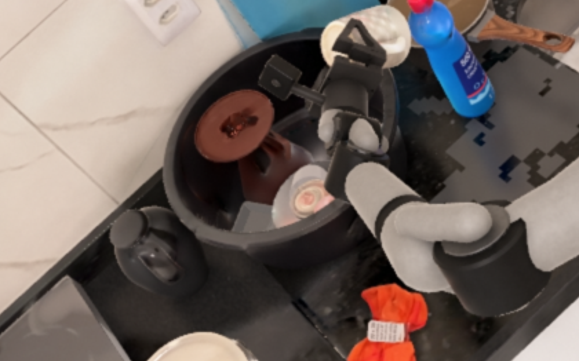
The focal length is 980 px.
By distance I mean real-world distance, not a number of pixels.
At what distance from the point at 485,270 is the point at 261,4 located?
842 mm

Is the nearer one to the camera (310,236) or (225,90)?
(310,236)

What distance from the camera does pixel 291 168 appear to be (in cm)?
154.6

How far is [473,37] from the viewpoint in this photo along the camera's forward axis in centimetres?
149.7

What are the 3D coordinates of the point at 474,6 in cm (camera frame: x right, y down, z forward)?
(28.6, -26.9, 151.4)

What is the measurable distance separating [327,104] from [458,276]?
43.0 centimetres

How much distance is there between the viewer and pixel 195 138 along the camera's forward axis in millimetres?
1514

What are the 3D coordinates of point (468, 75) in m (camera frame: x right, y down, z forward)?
(0.261, -0.154, 1.433)

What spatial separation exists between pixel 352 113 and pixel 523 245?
376mm

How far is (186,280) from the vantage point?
58.82 inches

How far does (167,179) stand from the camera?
1500 millimetres

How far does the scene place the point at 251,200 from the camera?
1582mm

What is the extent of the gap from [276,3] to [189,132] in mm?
248

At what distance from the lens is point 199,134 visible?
1519 millimetres

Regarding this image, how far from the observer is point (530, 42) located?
1.416 m

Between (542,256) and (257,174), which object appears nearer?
(542,256)

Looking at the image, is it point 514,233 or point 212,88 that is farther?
point 212,88
